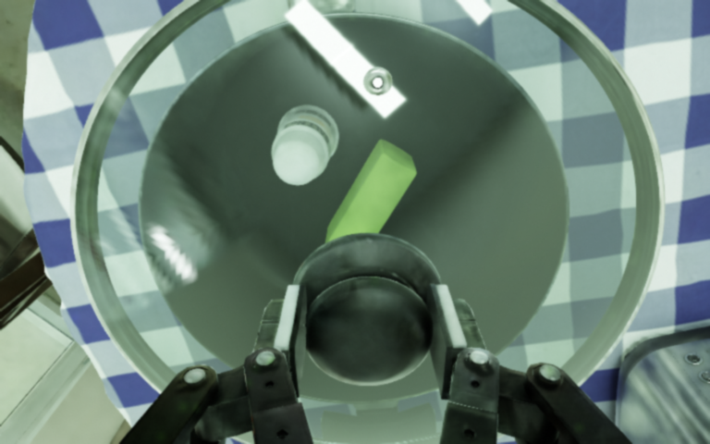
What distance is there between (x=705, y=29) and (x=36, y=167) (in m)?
0.49

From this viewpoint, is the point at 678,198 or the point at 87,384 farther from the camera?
the point at 87,384

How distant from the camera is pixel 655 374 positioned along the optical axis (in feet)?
1.26

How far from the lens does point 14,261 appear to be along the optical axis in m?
0.76

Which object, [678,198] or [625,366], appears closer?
[678,198]

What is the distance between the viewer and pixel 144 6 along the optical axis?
1.042 feet

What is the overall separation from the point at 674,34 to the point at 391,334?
307mm

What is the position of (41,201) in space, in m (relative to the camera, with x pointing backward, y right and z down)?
(-0.377, -0.251, -0.017)

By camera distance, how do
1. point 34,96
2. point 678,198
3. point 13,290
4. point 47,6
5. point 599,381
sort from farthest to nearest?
1. point 13,290
2. point 599,381
3. point 678,198
4. point 34,96
5. point 47,6

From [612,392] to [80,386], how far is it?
3.783 ft

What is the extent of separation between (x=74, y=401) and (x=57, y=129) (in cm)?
98.5

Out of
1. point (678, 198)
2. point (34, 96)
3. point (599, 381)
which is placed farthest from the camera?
point (599, 381)

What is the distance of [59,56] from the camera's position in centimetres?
33.2

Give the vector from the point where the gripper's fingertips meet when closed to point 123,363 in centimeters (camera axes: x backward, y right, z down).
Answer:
(-26.3, -22.3, 10.3)

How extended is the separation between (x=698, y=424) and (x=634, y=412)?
2.38 inches

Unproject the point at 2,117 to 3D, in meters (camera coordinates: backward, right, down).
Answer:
(-1.105, -0.827, -0.244)

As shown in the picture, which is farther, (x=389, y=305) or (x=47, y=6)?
(x=47, y=6)

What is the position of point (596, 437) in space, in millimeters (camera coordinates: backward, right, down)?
(-112, 57, 51)

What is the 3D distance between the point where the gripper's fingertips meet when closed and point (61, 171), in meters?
0.30

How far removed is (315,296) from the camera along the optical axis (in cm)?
17.8

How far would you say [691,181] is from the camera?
36.1cm

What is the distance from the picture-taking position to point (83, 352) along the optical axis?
1.29 m

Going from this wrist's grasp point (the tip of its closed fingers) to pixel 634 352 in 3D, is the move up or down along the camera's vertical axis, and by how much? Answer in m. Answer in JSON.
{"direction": "down", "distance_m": 0.084}

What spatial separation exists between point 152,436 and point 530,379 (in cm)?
9.7

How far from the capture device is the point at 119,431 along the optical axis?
1100mm

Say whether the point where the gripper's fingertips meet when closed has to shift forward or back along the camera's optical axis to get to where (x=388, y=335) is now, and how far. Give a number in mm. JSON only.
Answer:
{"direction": "back", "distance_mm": 25}

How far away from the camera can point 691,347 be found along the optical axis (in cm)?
38.9
